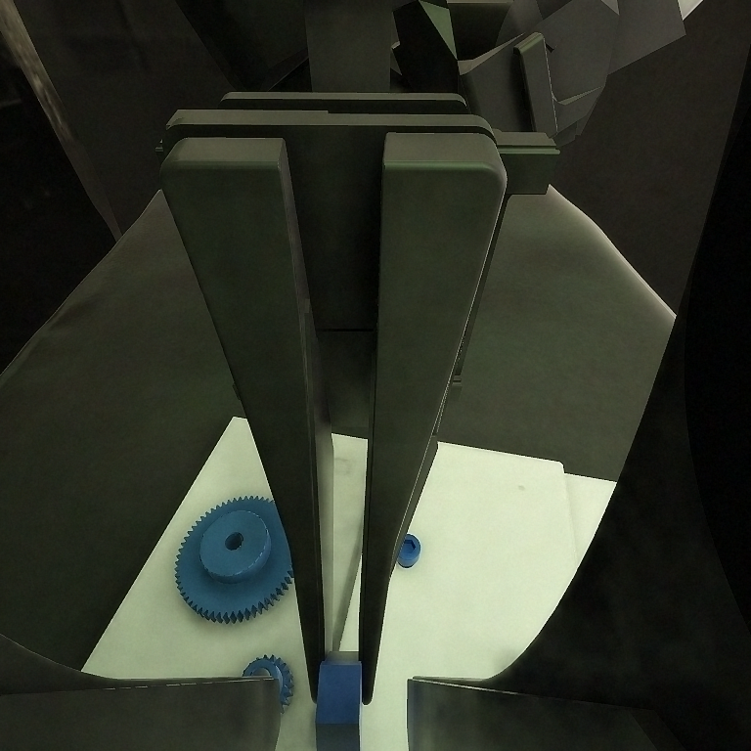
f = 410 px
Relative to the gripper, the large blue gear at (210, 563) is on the left.
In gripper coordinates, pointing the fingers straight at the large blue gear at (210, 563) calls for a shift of 7.2 centimeters to the left and 3.3 centimeters down.
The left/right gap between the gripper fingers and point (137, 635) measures 10.5 centimeters to the left.
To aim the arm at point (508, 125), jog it 5.3 centimeters to the right and 14.9 centimeters up.
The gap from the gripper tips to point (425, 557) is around 12.4 centimeters.
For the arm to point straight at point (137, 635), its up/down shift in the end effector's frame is 6.4 centimeters down.
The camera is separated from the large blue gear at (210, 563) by 19.7 centimeters.
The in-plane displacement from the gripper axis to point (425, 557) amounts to 3.2 centimeters to the right and 3.5 centimeters down.
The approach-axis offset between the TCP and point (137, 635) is 9.9 centimeters.
